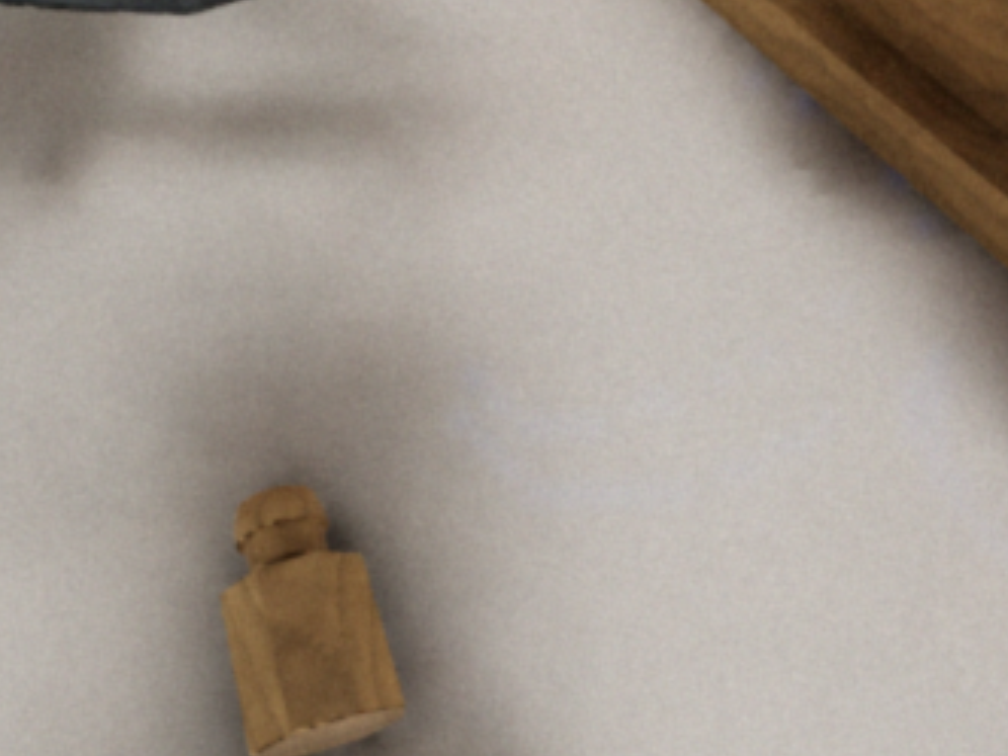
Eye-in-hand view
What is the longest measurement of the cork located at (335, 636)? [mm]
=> 37
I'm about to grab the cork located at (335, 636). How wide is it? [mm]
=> 20
